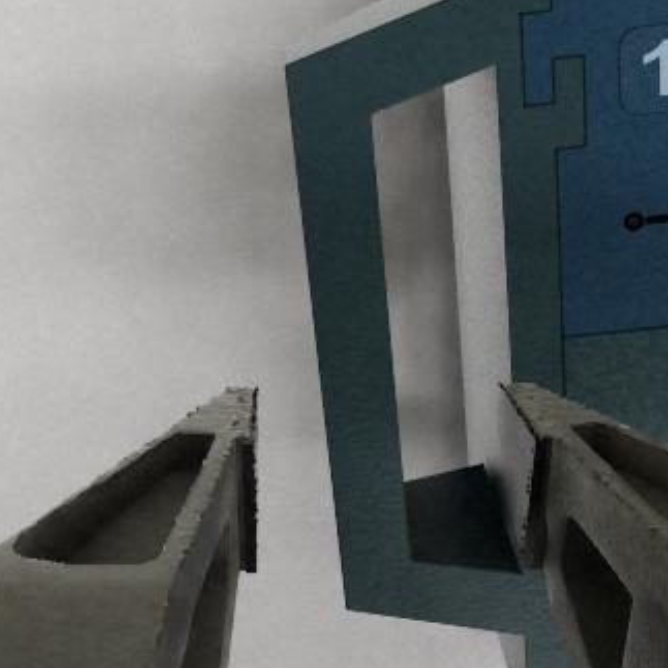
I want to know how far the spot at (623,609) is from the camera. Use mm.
124 mm.
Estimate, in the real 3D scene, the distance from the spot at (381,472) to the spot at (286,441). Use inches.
3.6 in.
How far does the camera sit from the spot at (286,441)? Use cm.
31.1 cm.
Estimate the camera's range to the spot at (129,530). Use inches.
4.4 in.
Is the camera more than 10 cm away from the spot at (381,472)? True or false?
True.
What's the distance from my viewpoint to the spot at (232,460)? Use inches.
4.9 in.
